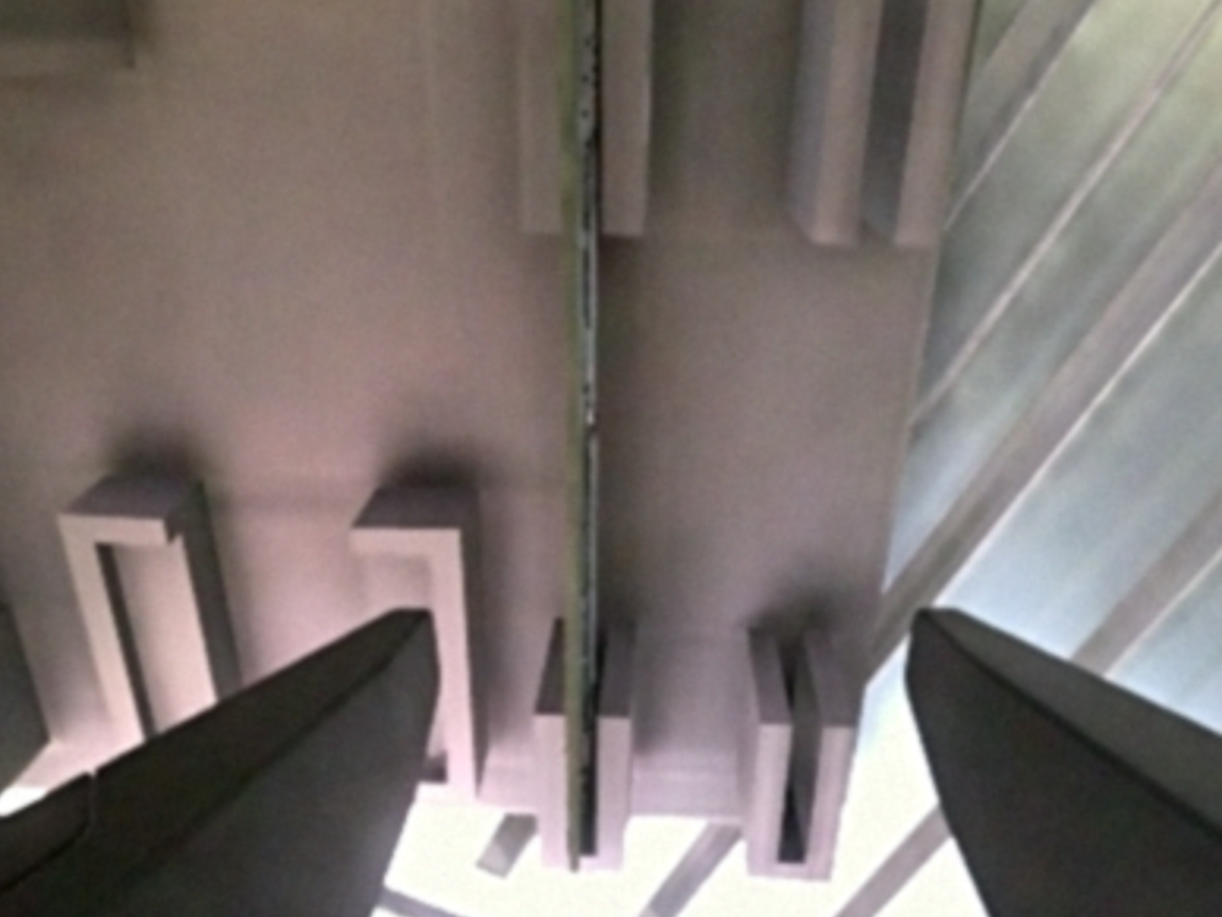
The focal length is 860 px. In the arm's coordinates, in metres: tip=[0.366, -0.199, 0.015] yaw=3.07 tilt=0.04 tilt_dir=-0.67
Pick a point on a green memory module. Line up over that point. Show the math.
Green memory module: at (568, 26)
Going straight down, the gripper lands at: (672, 417)
Gap right in the image ≈ -0.012 m
Gap up in the image ≈ 0.059 m
Image right, in the arm's axes = (cos(yaw), sin(yaw)) = (cos(3.07), sin(3.07)) = (-0.997, 0.072)
Image up, in the arm's axes = (-sin(yaw), cos(yaw)) = (-0.072, -0.997)
Move = gap right × image right + gap up × image up = -0.012 × (-0.997, 0.072) + 0.059 × (-0.072, -0.997) = (0.008, -0.060) m
Target = tip + move = (0.366, -0.199) + (0.008, -0.060) = (0.374, -0.259) m
Length of the move = √(0.008² + (-0.060)²) = 0.061 m
Already lined up (within 0.02 m)? 0.061 ≥ 0.02, so no
